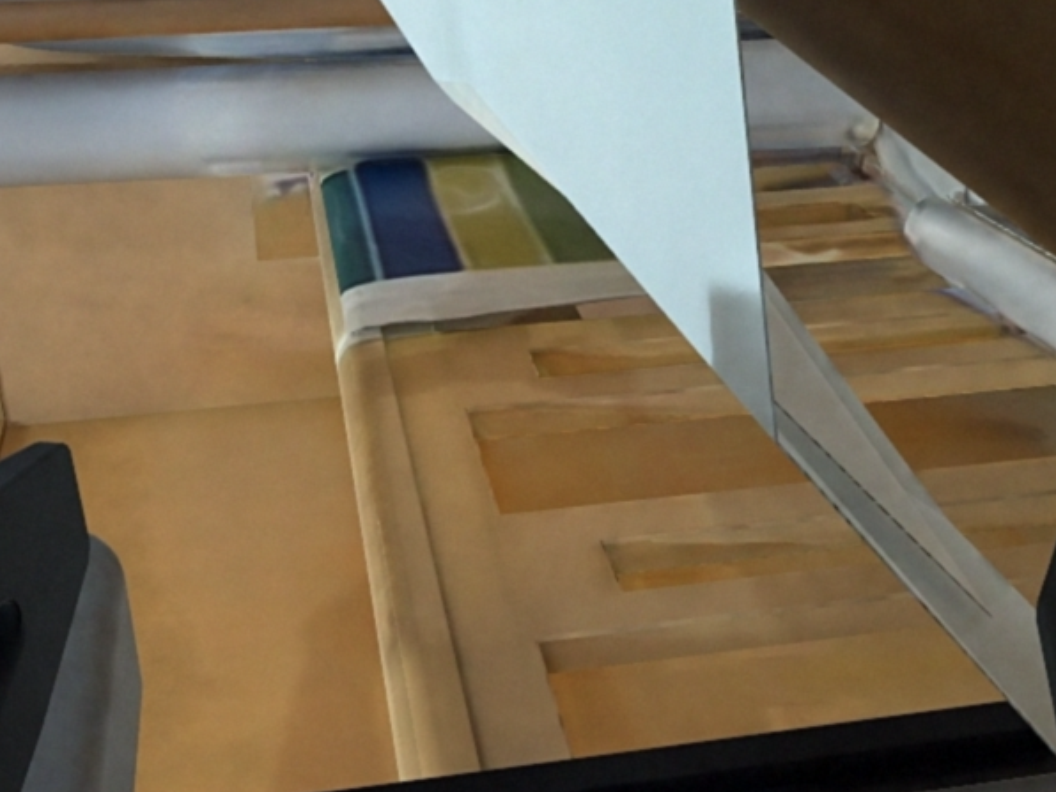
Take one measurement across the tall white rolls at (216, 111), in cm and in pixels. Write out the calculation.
True size ≈ 15.2 cm
Edge pixels: (214, 65), (219, 177)
Apparent size = sqrt((219 - 214)^2 + (177 - 65)^2) = 112 px
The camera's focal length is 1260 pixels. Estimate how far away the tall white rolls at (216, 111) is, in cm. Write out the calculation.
Distance from the camera = focal length * true size / apparent size = 1260 * 15.2 / 112 = 171.0 cm
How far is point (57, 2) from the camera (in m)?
1.55
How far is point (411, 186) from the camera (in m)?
1.66
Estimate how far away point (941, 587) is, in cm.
21.3
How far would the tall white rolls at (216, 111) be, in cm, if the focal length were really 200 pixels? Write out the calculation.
Distance from the camera = focal length * true size / apparent size = 200 * 15.2 / 112 = 27.1 cm
